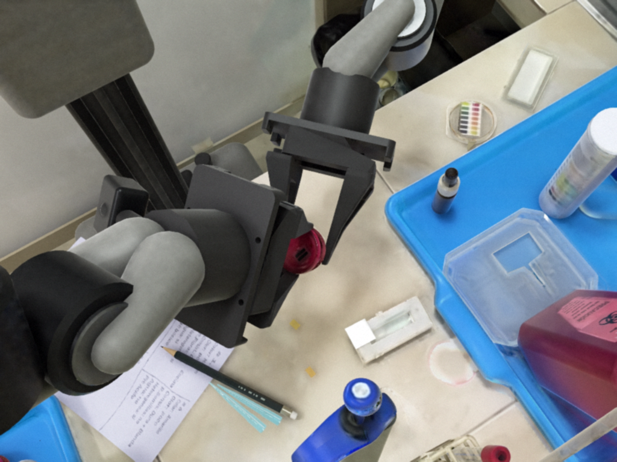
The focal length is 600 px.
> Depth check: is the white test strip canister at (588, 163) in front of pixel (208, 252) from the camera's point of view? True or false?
False
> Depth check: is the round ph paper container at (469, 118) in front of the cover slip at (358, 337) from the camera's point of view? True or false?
False
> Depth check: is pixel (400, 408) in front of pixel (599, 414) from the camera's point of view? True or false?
False
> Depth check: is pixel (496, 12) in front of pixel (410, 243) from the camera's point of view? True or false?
False
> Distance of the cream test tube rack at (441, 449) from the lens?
50.7 centimeters
